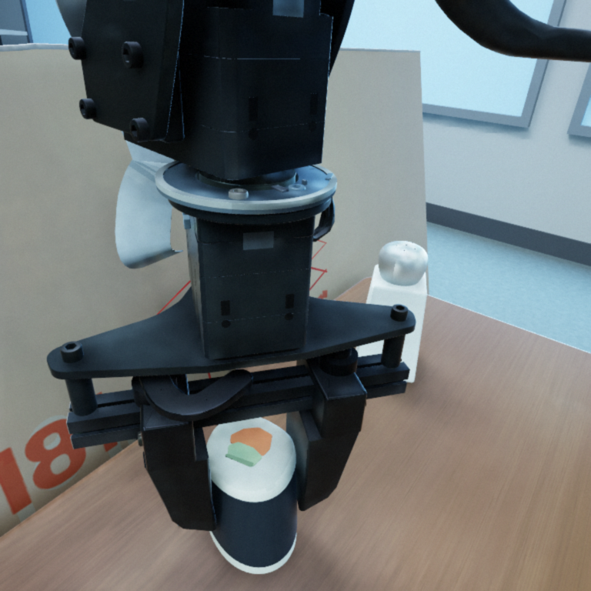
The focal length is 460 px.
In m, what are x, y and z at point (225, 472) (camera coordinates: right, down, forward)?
(-0.021, 0.054, 0.141)

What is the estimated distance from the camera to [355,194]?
364 mm

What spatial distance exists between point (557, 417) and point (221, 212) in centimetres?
22.9

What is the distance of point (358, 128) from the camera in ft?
1.17

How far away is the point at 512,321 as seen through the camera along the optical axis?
65.94 inches

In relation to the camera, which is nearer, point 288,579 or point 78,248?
point 288,579

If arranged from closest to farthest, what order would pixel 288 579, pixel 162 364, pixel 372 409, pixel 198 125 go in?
pixel 198 125, pixel 162 364, pixel 288 579, pixel 372 409

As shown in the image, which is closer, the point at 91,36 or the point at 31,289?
the point at 91,36

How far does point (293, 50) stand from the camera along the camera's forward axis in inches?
3.42

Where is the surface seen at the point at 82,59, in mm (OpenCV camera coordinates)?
(-45, -50, 99)

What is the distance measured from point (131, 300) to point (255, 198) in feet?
0.47

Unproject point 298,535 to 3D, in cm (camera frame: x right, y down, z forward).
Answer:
(0.1, 9.1, 17.6)

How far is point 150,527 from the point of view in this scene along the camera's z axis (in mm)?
176

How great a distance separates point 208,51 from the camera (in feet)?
0.27

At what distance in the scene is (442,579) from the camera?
16.5cm

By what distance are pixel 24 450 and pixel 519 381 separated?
250mm

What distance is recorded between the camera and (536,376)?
0.889 ft

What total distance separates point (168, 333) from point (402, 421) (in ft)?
0.48

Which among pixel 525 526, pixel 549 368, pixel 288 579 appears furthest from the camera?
pixel 549 368

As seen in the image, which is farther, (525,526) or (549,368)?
(549,368)

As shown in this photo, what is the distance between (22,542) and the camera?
0.550 ft

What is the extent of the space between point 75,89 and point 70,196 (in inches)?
1.67

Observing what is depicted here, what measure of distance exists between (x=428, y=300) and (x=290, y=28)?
282 millimetres
